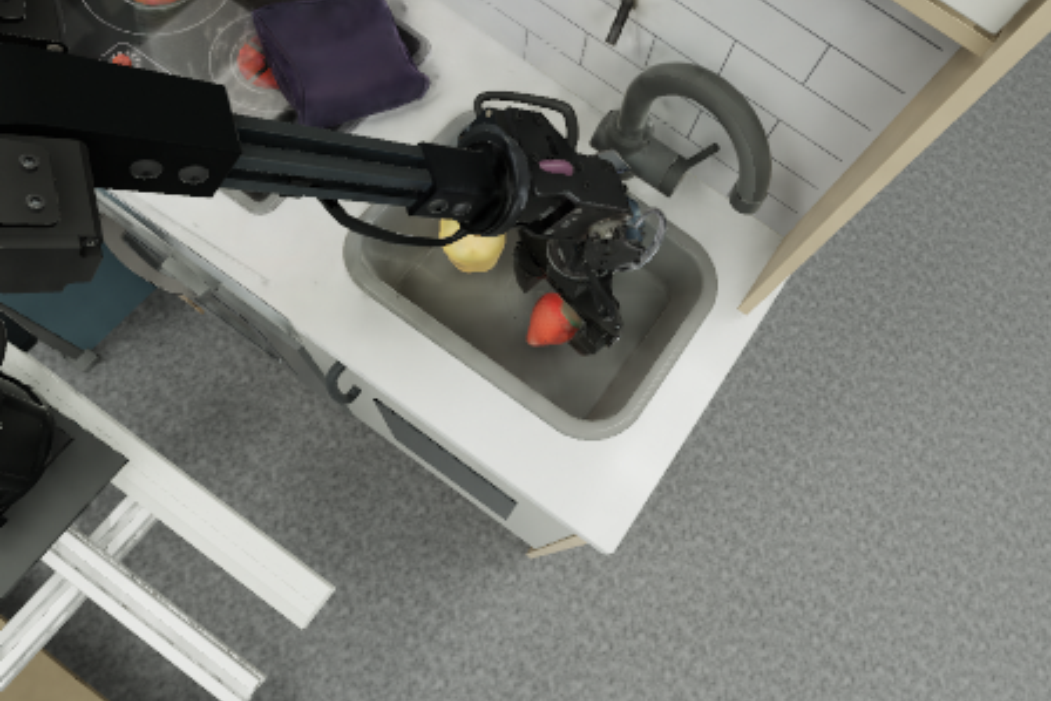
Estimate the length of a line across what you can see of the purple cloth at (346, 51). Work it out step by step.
Actual size ≈ 9.5 cm
Endpoints: (274, 75), (398, 34)
Size in the image = √((398 - 274)² + (75 - 34)²) = 131 px
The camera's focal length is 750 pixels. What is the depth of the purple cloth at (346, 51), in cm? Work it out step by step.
Depth = focal length × actual size / size in the image = 750 × 9.5 / 131 = 54.4 cm
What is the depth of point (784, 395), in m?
1.22
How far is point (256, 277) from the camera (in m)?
0.51
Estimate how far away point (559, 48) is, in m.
0.56
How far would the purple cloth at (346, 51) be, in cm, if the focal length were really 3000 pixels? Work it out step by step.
Depth = focal length × actual size / size in the image = 3000 × 9.5 / 131 = 217.6 cm
